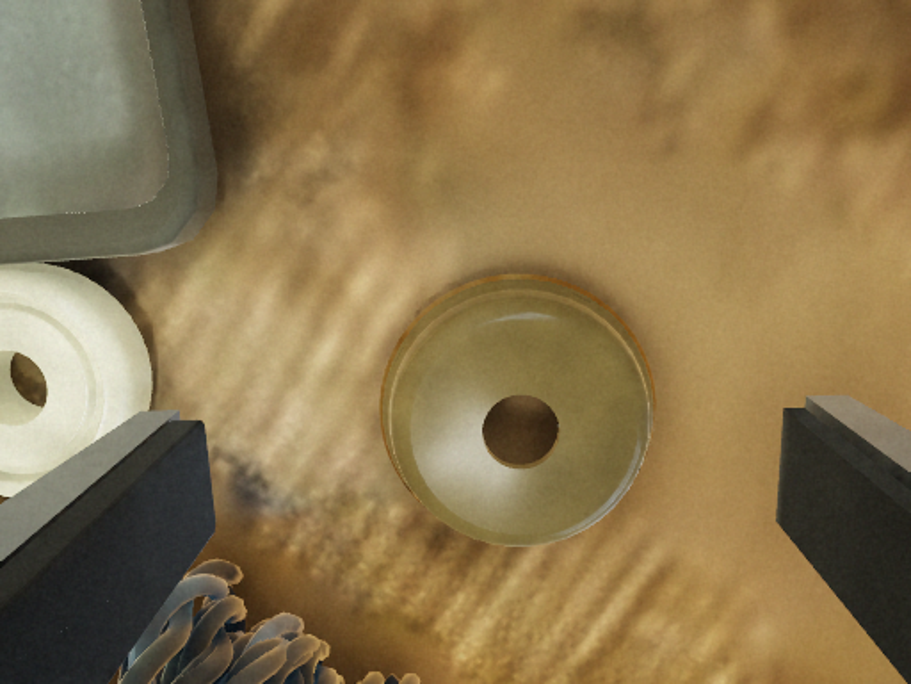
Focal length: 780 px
### Find the true width of the round disc at pixel [543, 342].
[A] 0.117 meters
[B] 0.041 meters
[C] 0.082 meters
[D] 0.058 meters
B

### What's the camera depth reading for the round disc at pixel [543, 342]?
[A] 0.111 meters
[B] 0.185 meters
A

